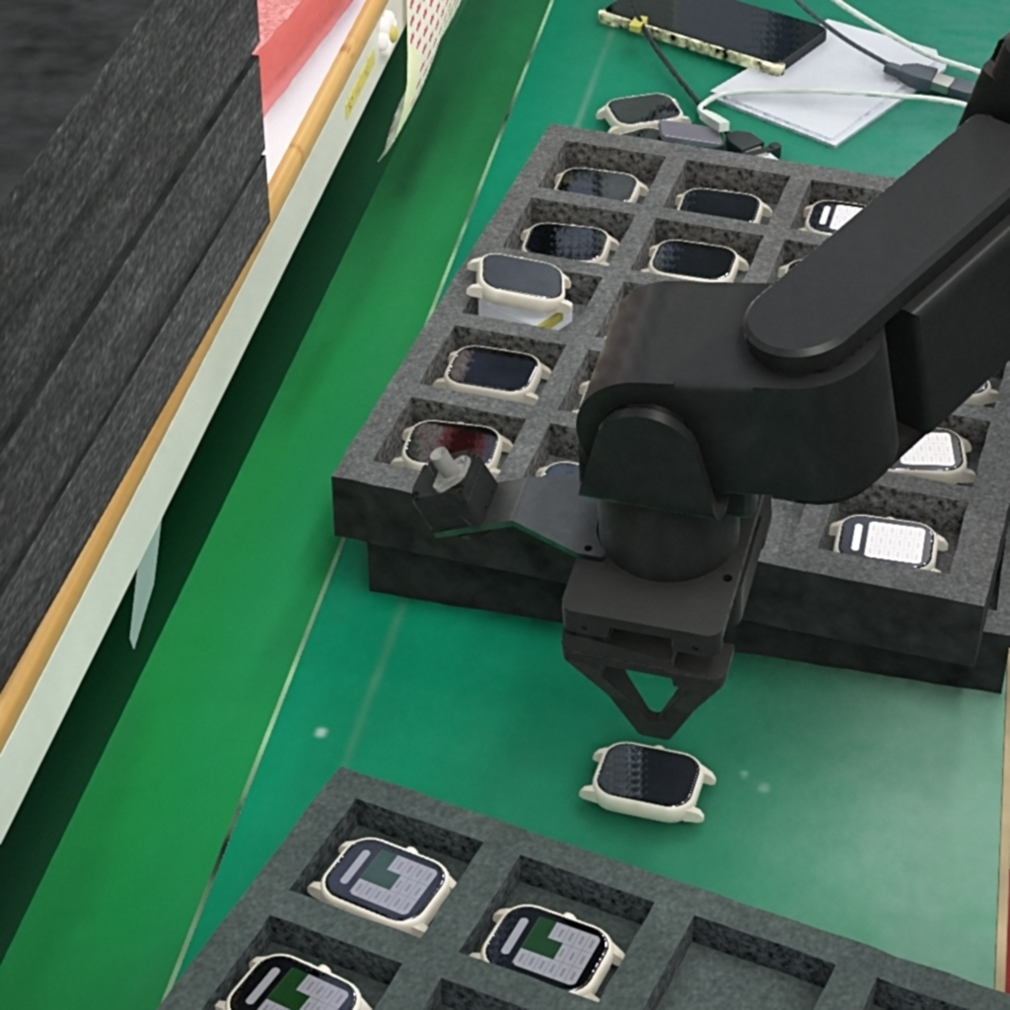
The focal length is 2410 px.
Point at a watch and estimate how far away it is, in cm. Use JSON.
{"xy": [524, 288], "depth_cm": 127.4}
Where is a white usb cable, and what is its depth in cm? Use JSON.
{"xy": [709, 119], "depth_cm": 154.7}
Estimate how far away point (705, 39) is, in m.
1.650
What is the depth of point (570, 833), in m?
1.073
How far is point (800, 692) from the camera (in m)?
1.146
